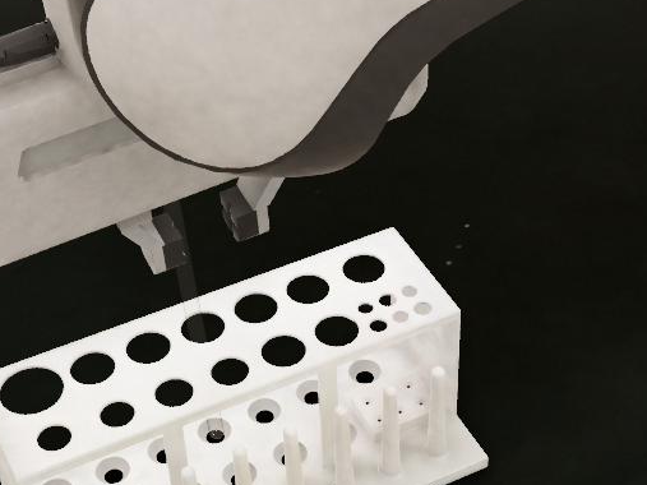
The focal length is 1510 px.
The white test tube rack located at (378, 467) lies at roughly 771 mm from the camera.
The point at (189, 189) lies at roughly 600 mm from the camera.
From the camera's viewpoint, the farther of the point at (426, 124) and the point at (629, 310) is the point at (426, 124).
The range from the camera to the point at (610, 61) is 1035 mm.
The distance from the camera to the point at (276, 255) is 902 mm.
The point at (300, 223) lies at roughly 923 mm from the camera.
The distance from the camera to the point at (431, 217) is 923 mm.
